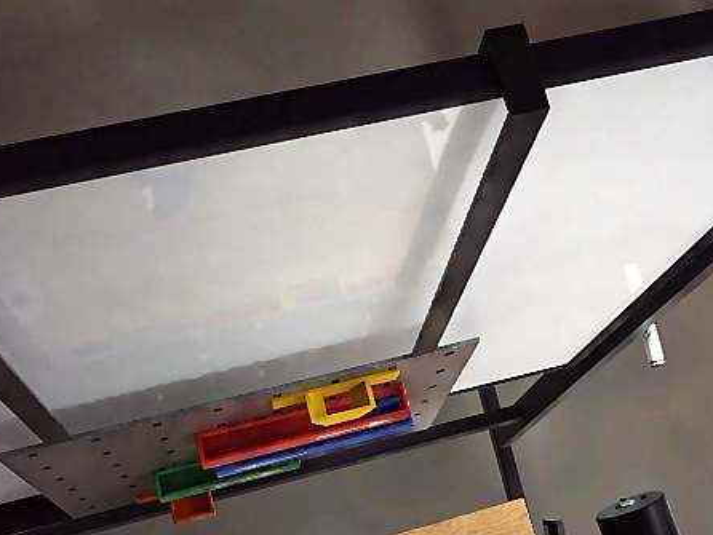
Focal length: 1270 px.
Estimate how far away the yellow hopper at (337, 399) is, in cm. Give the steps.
Actual size ≈ 3.3 cm
Edge pixels: (334, 383), (343, 421)
Size in pixels = √((343 − 334)² + (421 − 383)²) = 39 px
Depth = focal length × actual size ÷ size in pixels = 1270 × 3.3 ÷ 39 = 107.5 cm
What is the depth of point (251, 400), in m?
1.042
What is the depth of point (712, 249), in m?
1.084
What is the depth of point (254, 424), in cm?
112.0
